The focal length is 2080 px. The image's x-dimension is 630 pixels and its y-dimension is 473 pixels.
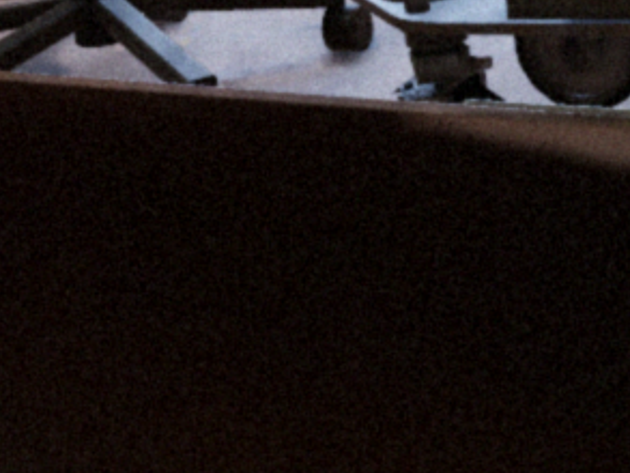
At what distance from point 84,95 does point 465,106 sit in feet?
0.337

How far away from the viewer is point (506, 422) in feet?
1.744

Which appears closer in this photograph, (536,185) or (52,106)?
(536,185)

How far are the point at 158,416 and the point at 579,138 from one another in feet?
0.706

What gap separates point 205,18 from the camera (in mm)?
2544

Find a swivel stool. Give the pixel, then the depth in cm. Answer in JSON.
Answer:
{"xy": [99, 18], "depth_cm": 221.4}

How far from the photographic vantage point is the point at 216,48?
241.5cm

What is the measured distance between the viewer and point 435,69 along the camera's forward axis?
168.5 centimetres

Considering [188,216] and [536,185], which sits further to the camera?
[188,216]

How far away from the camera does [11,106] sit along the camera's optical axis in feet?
1.699

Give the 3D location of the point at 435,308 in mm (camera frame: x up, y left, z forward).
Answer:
(-17, -29, 506)

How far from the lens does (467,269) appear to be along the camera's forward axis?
488mm

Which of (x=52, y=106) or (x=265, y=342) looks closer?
(x=52, y=106)

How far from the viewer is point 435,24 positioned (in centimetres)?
158.7

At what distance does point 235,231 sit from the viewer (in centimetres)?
51.8

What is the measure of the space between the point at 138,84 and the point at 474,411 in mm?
123

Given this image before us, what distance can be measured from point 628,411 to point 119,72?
75.39 inches

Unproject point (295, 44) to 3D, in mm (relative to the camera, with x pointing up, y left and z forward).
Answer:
(221, 22, 2385)
